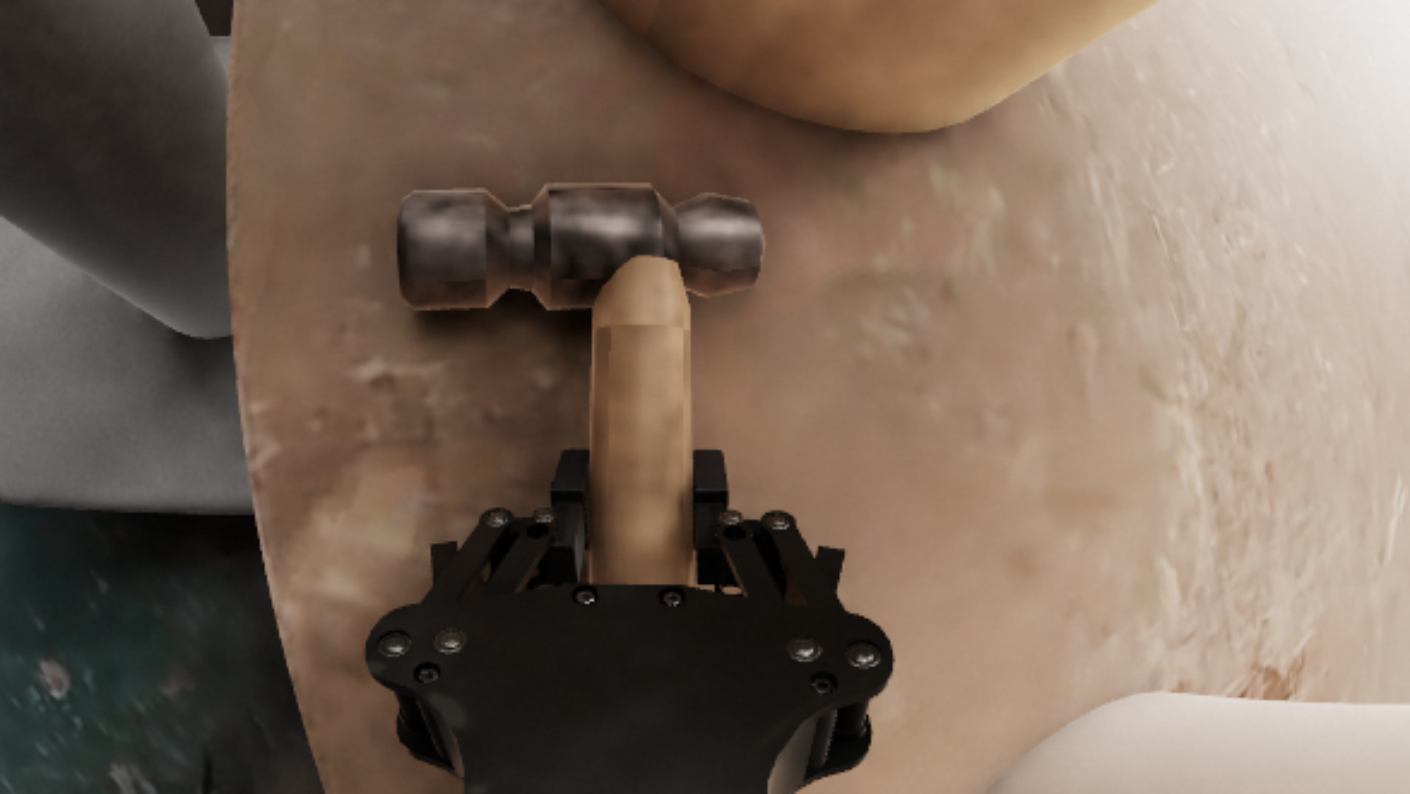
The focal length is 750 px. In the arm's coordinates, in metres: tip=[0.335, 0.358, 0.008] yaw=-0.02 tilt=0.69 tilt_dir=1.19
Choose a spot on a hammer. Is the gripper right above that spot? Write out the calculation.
Hammer: at (547, 253)
Going straight down, the gripper lands at: (636, 484)
Gap right in the image ≈ -0.027 m
Gap up in the image ≈ 0.052 m
Image right, in the arm's axes = (cos(yaw), sin(yaw)) = (cos(-0.02), sin(-0.02)) = (1.000, -0.020)
Image up, in the arm's axes = (-sin(yaw), cos(yaw)) = (0.020, 1.000)
Move = gap right · image right + gap up · image up = -0.027 · (1.000, -0.020) + 0.052 · (0.020, 1.000) = (-0.026, 0.053) m
Goal = tip + move = (0.335, 0.358) + (-0.026, 0.053) = (0.309, 0.411) m
Distance to move = √((-0.026)² + 0.053²) = 0.059 m
Lined up (within 0.02 m)? 0.059 ≥ 0.02, so no
